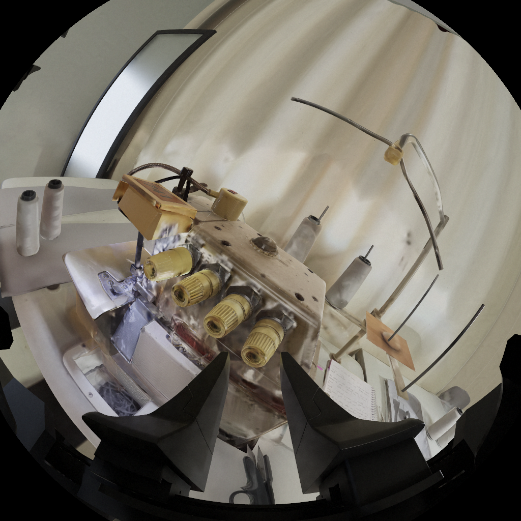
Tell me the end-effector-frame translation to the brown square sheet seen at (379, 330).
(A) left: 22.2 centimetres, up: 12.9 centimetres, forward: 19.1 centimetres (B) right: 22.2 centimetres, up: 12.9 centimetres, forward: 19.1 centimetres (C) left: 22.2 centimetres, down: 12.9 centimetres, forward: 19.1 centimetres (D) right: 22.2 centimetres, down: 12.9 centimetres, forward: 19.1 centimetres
D
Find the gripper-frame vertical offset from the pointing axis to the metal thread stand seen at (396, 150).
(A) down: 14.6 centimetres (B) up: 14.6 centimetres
B
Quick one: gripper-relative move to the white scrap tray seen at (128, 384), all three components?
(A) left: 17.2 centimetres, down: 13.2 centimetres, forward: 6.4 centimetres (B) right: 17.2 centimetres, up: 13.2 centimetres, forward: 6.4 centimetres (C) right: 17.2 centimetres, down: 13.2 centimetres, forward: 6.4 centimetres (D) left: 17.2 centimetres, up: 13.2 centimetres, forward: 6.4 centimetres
A
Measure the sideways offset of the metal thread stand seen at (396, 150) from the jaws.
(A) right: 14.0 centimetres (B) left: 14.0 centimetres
A
